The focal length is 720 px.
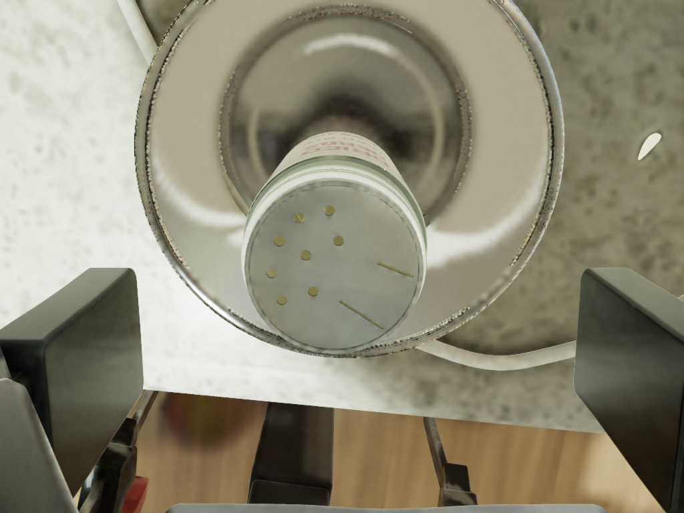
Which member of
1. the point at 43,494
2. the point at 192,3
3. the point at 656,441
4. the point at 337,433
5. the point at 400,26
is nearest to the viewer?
the point at 43,494

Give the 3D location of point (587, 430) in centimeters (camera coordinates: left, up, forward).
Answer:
(-9.8, -7.0, 28.7)

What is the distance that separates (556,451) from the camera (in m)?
1.29

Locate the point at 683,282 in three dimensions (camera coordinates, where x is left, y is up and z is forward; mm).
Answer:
(-128, -10, 270)

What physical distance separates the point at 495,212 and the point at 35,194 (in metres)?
0.17

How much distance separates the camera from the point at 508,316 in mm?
273

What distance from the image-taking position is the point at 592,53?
0.820 feet

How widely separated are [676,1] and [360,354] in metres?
0.17

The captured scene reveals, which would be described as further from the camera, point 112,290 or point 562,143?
point 562,143

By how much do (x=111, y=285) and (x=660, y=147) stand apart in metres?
0.22

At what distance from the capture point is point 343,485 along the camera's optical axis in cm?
130.9

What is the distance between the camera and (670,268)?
0.880 ft

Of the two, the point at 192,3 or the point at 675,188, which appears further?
the point at 675,188

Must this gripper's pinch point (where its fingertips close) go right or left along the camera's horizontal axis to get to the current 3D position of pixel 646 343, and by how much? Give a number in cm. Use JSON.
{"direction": "right", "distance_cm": 3.5}

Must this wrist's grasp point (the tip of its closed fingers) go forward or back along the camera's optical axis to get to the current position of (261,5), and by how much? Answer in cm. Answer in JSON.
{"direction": "forward", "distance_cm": 8.4}

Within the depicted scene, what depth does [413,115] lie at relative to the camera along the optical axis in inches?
9.96

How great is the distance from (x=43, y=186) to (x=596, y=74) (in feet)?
0.66

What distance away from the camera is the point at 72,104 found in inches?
10.00

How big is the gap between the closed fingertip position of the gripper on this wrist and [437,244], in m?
0.12

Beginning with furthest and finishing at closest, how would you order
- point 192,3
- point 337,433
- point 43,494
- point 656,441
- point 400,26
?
point 337,433, point 400,26, point 192,3, point 656,441, point 43,494

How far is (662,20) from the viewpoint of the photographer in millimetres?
247

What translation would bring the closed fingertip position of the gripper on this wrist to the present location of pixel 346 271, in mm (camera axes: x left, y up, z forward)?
(2, 7, 36)

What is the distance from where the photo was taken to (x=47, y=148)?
25.8 cm

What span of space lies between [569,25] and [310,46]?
0.294 feet

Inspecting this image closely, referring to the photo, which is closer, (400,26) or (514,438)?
(400,26)

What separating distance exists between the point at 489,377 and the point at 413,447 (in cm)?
105.6

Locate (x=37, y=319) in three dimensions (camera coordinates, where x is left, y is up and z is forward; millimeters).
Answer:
(36, -7, 85)
